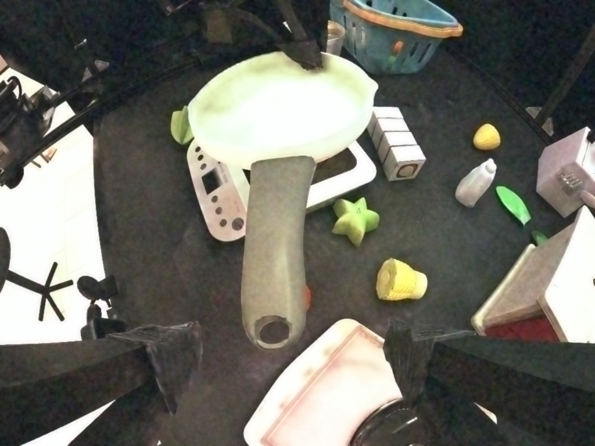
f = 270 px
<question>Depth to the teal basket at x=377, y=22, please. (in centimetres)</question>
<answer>28.0</answer>
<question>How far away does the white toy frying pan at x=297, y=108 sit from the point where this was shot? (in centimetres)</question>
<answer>18.4</answer>
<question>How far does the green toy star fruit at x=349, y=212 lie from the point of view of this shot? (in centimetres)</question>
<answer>25.1</answer>
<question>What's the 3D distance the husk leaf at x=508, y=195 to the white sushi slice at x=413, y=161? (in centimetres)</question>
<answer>16.8</answer>
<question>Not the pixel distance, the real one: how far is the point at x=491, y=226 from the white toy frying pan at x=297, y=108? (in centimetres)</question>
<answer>27.2</answer>
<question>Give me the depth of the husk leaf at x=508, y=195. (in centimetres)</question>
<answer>29.1</answer>
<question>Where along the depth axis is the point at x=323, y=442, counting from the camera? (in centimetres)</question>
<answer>18.0</answer>
